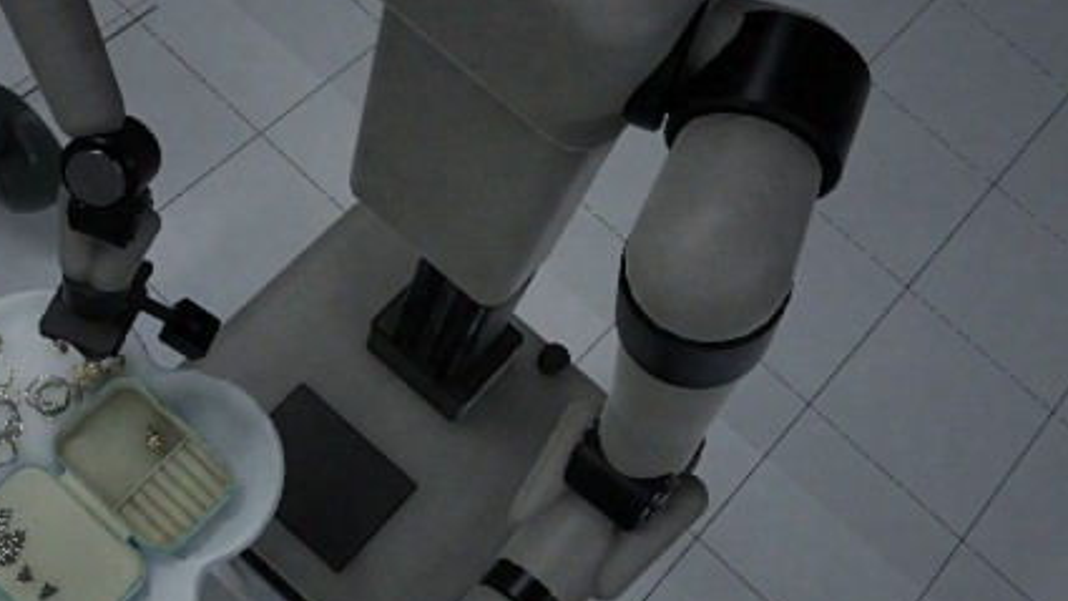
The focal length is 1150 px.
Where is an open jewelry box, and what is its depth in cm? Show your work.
Pixel: (202, 474)
Edges: (138, 532), (213, 457)
Apparent size = √((213 - 138)² + (532 - 457)²) = 106 px
Physical size ≈ 9.7 cm
Depth = focal length · physical size / apparent size = 1150 · 9.7 / 106 = 105.2 cm
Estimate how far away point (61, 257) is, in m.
0.956
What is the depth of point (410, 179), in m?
0.859
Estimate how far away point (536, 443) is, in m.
1.490
